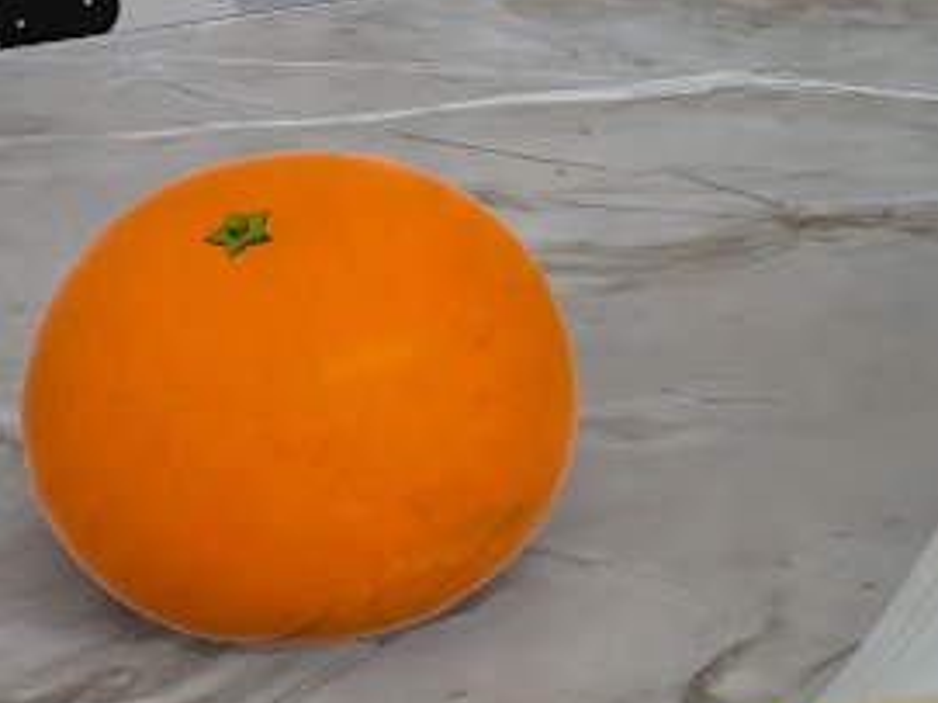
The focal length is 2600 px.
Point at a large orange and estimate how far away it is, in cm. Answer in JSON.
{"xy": [330, 327], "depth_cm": 32.6}
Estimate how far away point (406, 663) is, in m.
0.343
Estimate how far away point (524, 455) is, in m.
0.340
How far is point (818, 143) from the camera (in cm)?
54.6
